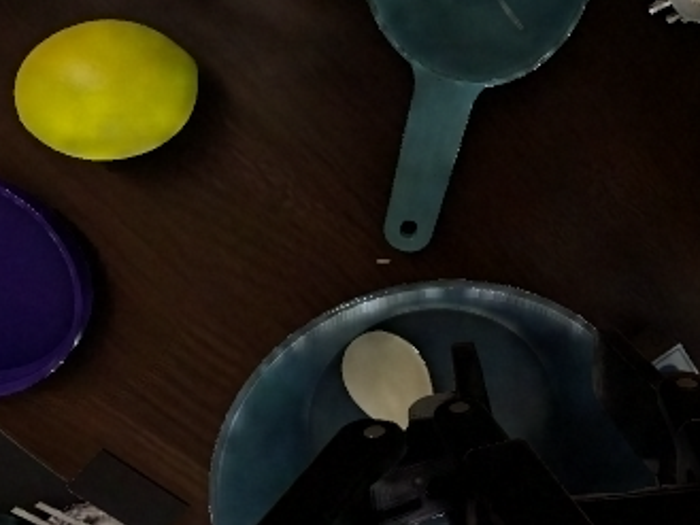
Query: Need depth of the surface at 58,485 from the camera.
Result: roughly 106.9 cm
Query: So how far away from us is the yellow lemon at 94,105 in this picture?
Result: roughly 21.3 cm
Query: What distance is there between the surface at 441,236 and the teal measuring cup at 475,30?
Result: roughly 8.6 cm
